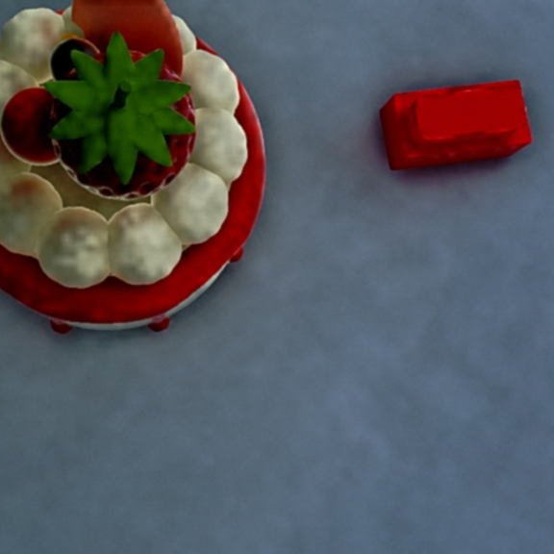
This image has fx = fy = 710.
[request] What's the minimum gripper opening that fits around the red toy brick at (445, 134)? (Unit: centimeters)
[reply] 1.8 centimeters
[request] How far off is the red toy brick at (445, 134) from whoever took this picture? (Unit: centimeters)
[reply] 16.2 centimeters
